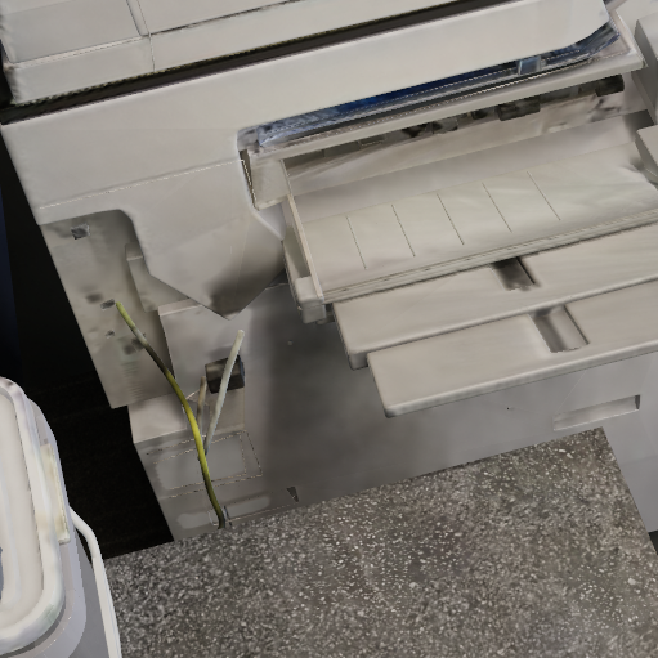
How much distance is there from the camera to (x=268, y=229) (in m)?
1.349

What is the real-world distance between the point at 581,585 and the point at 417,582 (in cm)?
11.8

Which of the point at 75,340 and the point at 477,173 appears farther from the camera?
the point at 75,340

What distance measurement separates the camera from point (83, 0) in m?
1.110

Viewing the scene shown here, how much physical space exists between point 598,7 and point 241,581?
0.566 metres

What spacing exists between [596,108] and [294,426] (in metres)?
0.478

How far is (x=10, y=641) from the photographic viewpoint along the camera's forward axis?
796 mm

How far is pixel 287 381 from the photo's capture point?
5.035 ft

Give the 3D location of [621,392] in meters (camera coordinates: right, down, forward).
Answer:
(0.340, 0.073, 1.682)

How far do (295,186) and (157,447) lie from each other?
0.352 meters

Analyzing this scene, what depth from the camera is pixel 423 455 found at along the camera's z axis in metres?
1.696

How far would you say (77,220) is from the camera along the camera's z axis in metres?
1.334

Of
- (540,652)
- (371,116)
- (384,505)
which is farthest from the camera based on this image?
(371,116)

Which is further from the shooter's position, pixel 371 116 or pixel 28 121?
pixel 371 116

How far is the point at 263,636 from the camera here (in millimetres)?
1045

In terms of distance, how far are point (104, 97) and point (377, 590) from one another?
1.498 ft

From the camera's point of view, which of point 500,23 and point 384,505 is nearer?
point 384,505

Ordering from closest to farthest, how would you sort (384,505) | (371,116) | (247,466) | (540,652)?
(540,652), (384,505), (371,116), (247,466)

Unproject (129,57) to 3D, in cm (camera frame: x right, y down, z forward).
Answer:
(-15.9, -21.6, 116.1)

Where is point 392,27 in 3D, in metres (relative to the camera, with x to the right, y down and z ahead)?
(0.052, -0.248, 1.197)

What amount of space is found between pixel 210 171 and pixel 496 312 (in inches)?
11.49

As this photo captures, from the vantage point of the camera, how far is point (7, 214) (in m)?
2.570

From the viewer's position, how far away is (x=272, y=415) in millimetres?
1574
